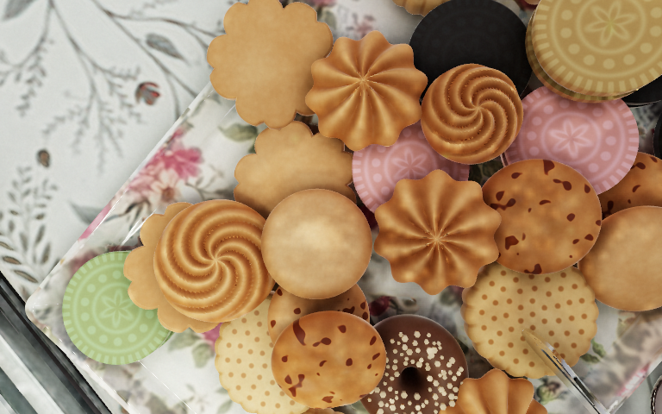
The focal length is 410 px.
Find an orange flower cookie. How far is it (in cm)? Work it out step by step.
Location: (390, 90)
Edges: (322, 135), (411, 46)
Size in the image = sqrt((411 - 322)^2 + (135 - 46)^2) = 126 px
Actual size ≈ 4.7 cm
Distance = focal length * actual size / size in the image = 410 * 4.7 / 126 = 15.3 cm
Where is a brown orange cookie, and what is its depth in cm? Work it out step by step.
Location: (324, 348)
Edges: (271, 370), (385, 347)
Size in the image = sqrt((385 - 271)^2 + (370 - 347)^2) = 116 px
Actual size ≈ 4.2 cm
Distance = focal length * actual size / size in the image = 410 * 4.2 / 116 = 14.8 cm
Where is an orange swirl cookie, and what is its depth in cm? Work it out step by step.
Location: (451, 107)
Edges: (425, 137), (517, 91)
Size in the image = sqrt((517 - 425)^2 + (137 - 91)^2) = 103 px
Actual size ≈ 3.6 cm
Distance = focal length * actual size / size in the image = 410 * 3.6 / 103 = 14.3 cm
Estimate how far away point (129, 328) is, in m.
0.17
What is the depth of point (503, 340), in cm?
16.1
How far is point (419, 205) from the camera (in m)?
0.15
